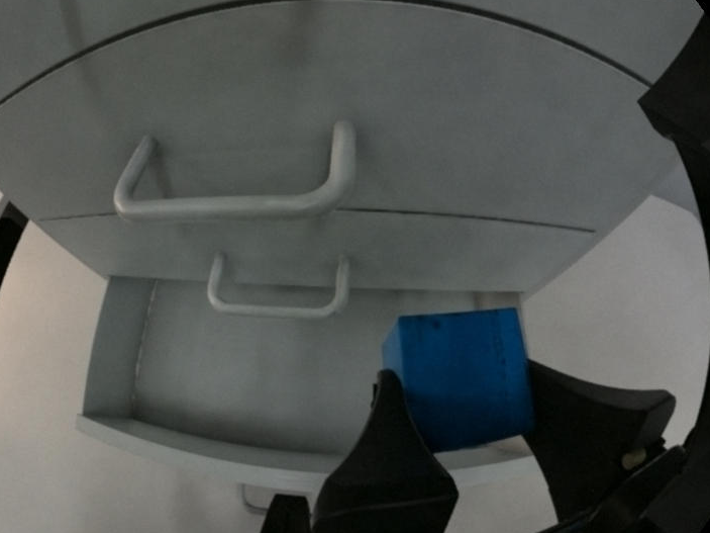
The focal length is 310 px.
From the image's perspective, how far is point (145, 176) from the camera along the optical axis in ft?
0.30

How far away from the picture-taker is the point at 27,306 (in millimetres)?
248

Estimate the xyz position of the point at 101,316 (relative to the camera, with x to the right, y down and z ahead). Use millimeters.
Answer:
(-186, 36, 168)

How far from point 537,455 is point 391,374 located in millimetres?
65

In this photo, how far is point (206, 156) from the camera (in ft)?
0.28

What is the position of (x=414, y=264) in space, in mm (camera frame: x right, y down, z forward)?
(30, -1, 152)

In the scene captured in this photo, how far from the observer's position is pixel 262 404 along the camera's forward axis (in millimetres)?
208

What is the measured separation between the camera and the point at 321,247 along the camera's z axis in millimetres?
139

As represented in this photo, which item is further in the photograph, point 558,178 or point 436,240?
point 436,240

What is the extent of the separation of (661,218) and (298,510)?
691 mm

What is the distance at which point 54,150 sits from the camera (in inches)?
2.75

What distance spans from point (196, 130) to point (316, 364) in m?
0.19

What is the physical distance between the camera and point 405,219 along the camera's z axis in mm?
118

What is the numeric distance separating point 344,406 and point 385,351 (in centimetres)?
10.4

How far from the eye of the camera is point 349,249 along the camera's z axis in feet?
0.46

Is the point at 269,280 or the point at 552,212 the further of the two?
the point at 269,280

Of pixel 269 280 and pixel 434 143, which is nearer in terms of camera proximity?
pixel 434 143

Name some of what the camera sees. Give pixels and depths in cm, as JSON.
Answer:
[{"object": "blue block", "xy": [449, 407], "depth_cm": 8.9}]
